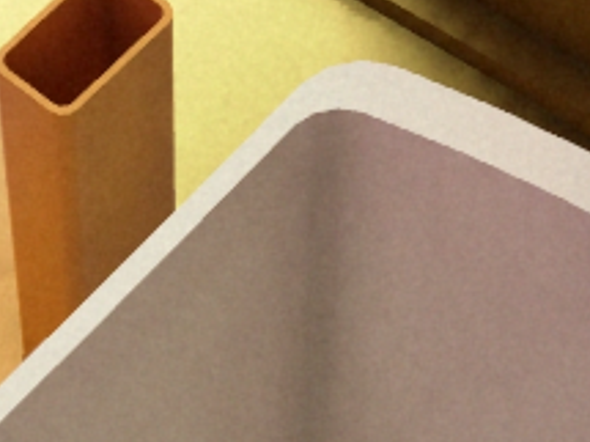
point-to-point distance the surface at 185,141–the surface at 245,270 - 71.8cm
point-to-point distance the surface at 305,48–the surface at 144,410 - 74.8cm
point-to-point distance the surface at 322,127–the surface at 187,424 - 6.6cm
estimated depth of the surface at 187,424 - 83.4cm
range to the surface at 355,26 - 156.3cm
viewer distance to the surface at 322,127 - 81.1cm
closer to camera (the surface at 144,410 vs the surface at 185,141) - the surface at 144,410
